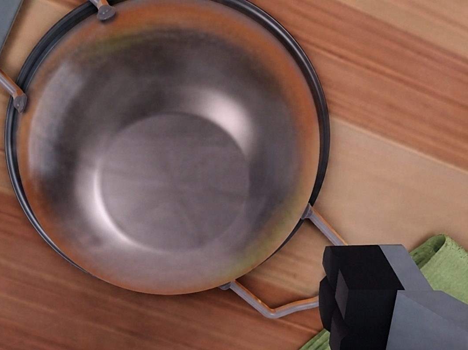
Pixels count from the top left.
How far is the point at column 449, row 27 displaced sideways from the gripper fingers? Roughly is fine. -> 9 cm right
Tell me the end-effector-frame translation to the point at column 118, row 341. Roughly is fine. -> 1 cm left / 7 cm down / 5 cm forward
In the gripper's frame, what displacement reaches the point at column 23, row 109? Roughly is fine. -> 3 cm left / 2 cm up / 5 cm forward
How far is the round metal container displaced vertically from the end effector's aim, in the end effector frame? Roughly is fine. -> 2 cm up
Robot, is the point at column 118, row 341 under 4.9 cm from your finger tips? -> nope
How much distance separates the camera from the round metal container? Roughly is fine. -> 14 cm
